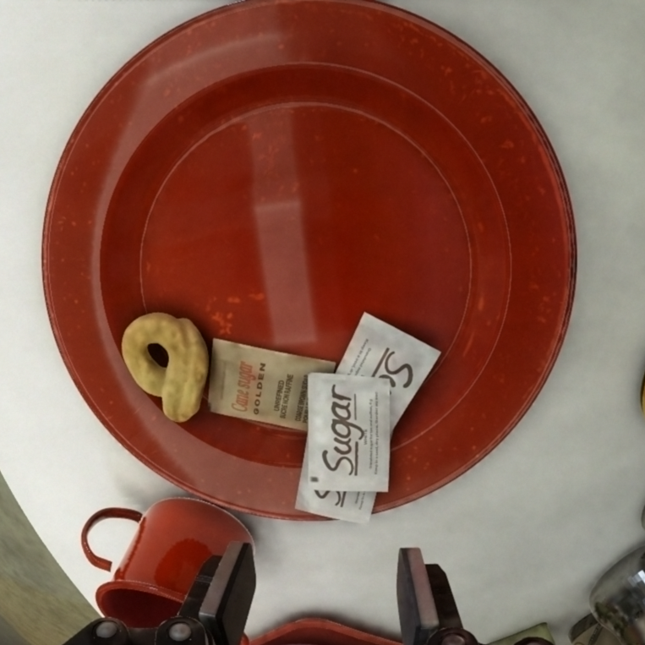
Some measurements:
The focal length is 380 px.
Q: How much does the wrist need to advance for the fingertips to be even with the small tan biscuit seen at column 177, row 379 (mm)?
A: Approximately 58 mm.
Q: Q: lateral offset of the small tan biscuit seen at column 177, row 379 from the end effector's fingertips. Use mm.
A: Something like 69 mm to the left.
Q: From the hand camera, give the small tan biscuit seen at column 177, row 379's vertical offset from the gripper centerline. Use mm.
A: Looks like 49 mm up.
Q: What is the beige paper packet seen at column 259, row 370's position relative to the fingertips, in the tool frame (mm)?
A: It needs 34 mm to the left, 50 mm up and 78 mm forward.
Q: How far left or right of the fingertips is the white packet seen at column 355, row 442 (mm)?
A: Approximately 13 mm to the right.
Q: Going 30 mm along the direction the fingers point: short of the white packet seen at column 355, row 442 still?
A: Yes
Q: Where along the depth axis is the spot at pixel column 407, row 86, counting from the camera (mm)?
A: The camera is 137 mm from the spot at pixel column 407, row 86.
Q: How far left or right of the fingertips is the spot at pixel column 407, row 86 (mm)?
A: Best guess: 33 mm to the right.
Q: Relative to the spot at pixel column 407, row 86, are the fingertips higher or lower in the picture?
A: The fingertips are lower in the picture.
